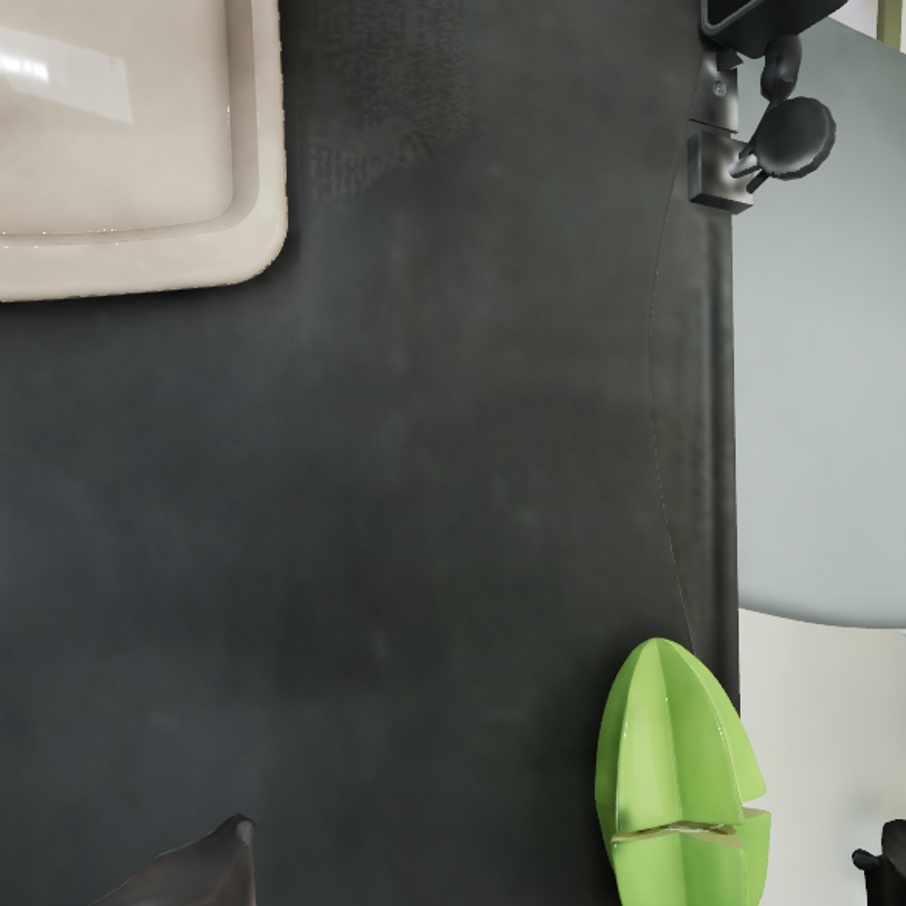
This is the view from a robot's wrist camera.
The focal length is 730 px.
I need to line up with the spot at column 223, row 784. How far sideways? Give it in meters.
Left: 0.074 meters.
is the spot at column 186, row 790 more right than the gripper fingers
No.
Going 0.044 meters along the direction the fingers point: short of the spot at column 186, row 790 still?
Yes.
What is the projected distance from the fingertips to the spot at column 668, row 610 along the approach direction? Give it in meters.
Approximately 0.148 meters.
